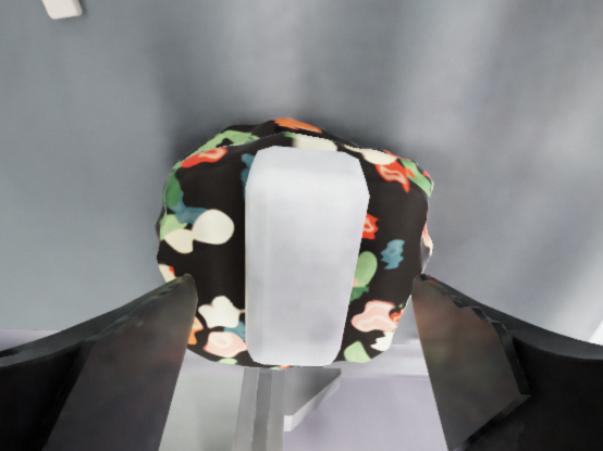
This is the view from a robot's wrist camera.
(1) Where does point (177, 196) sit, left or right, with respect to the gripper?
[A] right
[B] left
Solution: B
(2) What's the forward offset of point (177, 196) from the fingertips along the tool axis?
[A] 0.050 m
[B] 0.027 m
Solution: B
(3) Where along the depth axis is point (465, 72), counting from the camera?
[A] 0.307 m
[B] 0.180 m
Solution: B
